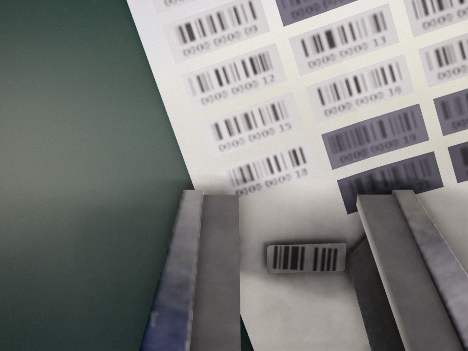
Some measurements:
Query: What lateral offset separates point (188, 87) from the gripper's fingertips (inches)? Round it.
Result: left: 1 in
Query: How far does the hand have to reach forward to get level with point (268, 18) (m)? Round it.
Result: 0.02 m
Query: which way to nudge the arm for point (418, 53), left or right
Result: right
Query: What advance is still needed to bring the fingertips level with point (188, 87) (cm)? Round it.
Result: 2 cm
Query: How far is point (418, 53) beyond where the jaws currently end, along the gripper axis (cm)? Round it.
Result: 2 cm
